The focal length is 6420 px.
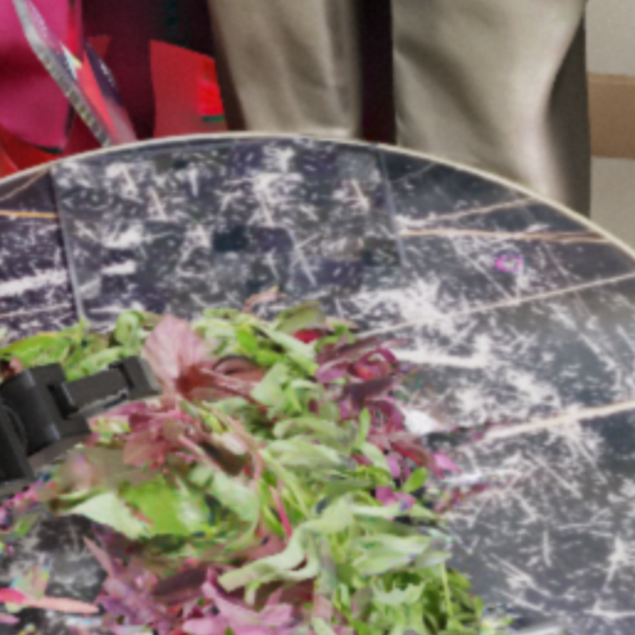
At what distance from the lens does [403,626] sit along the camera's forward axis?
15.109 feet

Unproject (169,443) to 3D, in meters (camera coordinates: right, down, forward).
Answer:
(-0.108, 0.092, 4.662)

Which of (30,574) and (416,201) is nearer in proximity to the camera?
(30,574)

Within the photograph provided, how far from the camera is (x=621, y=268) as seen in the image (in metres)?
4.881

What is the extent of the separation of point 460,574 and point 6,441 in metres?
0.480

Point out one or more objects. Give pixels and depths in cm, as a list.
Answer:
- black tablet (109,124): 504.5 cm

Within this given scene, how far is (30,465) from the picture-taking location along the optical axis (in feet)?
14.055

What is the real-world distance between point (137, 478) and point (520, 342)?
1.128ft

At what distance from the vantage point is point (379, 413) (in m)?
4.772

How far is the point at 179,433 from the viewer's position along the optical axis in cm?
467.4

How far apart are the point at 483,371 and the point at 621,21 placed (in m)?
1.157

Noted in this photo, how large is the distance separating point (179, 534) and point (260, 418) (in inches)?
4.74

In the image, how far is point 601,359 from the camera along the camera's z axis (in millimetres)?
4816

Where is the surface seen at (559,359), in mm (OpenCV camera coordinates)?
(181, 32, 4815)

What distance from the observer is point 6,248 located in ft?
16.012

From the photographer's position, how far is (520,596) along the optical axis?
183.15 inches
